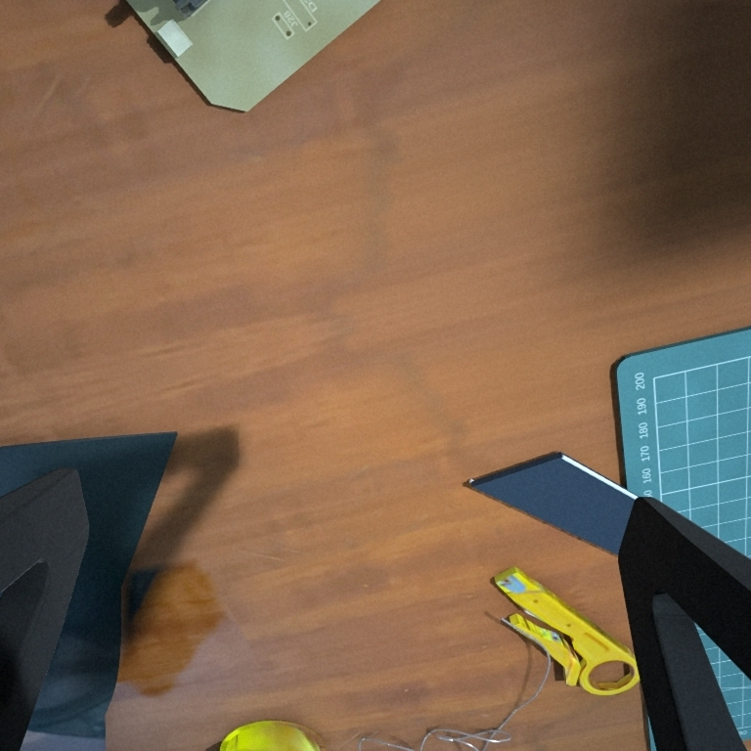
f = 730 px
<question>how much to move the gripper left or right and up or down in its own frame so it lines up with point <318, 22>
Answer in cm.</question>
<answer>1.3 cm to the left, then 6.2 cm up</answer>
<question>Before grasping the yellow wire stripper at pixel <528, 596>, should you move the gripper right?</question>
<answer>yes</answer>
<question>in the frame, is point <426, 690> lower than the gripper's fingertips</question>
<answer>yes</answer>
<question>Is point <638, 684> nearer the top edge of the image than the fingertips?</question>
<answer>no</answer>
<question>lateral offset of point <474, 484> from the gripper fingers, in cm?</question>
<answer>3.6 cm to the right</answer>
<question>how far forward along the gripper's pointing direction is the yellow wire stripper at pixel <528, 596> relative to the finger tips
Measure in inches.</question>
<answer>4.2 in</answer>
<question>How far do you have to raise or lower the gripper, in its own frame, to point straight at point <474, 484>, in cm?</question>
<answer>8.2 cm down</answer>
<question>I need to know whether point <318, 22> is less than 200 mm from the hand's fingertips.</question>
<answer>yes</answer>
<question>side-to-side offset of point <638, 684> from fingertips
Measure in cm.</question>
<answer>11.4 cm to the right</answer>
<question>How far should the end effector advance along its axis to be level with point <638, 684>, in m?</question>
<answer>0.108 m</answer>
